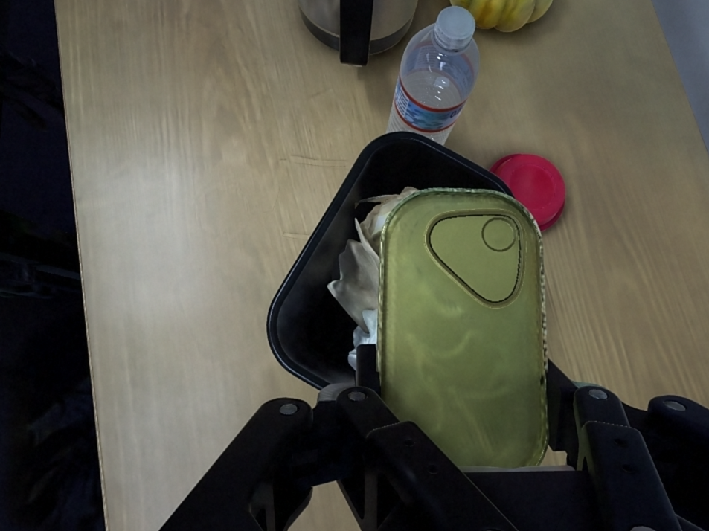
> To point my fingers straight at the clear water bottle at (440, 95), up or down in my image?
Up.
> How far forward of the tool tip is the clear water bottle at (440, 95), along the tool axis?
Approximately 7.6 inches.
